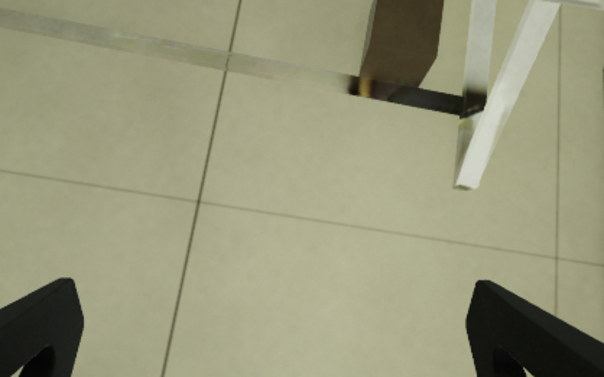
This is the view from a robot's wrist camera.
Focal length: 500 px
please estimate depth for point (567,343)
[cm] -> That's 7.9 cm.
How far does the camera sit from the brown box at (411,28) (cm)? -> Close to 108.1 cm.
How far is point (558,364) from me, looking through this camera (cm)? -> Estimated at 8.0 cm.
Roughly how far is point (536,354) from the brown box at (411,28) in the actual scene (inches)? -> About 42.5 in.
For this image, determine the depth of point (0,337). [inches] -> That's 3.1 in.
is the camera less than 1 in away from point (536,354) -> no
